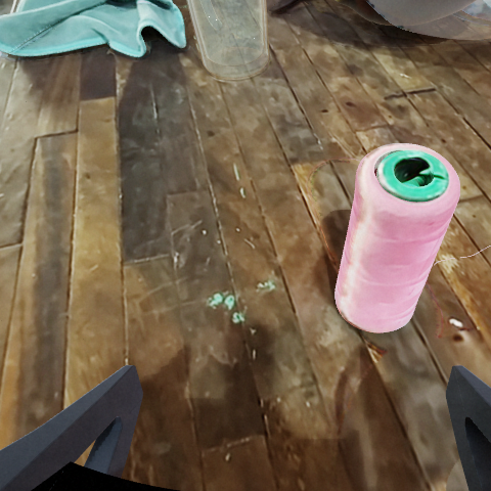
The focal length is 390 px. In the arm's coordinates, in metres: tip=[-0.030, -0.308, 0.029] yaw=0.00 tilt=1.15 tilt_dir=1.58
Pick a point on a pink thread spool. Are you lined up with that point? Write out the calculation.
Pink thread spool: at (406, 248)
Spot straight below the gripper: (300, 442)
Gap right in the image ≈ 0.049 m
Gap up in the image ≈ 0.062 m
Image right, in the arm's axes = (cos(yaw), sin(yaw)) = (cos(0.00), sin(0.00)) = (1.000, 0.000)
Image up, in the arm's axes = (-sin(yaw), cos(yaw)) = (0.000, 1.000)
Move = gap right × image right + gap up × image up = 0.049 × (1.000, 0.000) + 0.062 × (0.000, 1.000) = (0.049, 0.062) m
Target = tip + move = (-0.030, -0.308) + (0.049, 0.062) = (0.019, -0.246) m
Distance to move = √(0.049² + 0.062²) = 0.079 m
Lined up (within 0.02 m)? 0.079 ≥ 0.02, so no
